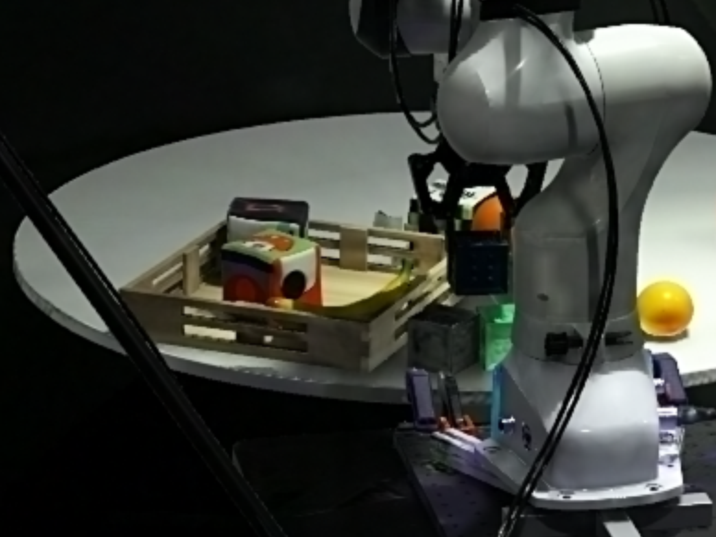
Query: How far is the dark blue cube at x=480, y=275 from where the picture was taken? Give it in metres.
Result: 4.35
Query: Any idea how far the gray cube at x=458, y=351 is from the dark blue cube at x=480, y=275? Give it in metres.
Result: 0.09
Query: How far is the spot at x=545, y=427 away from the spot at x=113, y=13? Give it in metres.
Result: 1.78
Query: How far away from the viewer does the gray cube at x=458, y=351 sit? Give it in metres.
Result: 4.39
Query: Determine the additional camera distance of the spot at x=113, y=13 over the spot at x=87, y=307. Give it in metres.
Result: 0.85
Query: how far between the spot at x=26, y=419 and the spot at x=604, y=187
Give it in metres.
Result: 1.96
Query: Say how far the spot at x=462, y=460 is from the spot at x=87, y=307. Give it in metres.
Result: 0.77
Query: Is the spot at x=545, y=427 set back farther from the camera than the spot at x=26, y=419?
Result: No.
